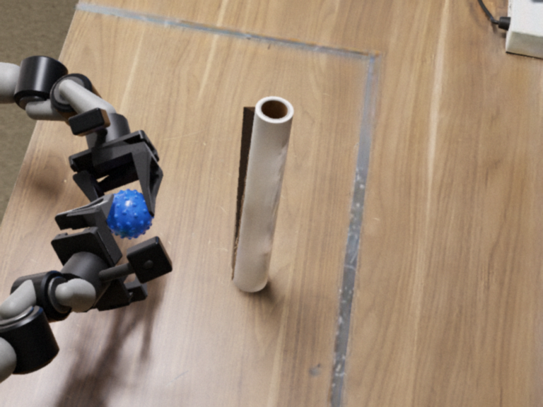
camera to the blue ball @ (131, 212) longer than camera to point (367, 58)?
no
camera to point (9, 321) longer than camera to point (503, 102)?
no
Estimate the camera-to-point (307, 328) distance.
approximately 6.8 ft
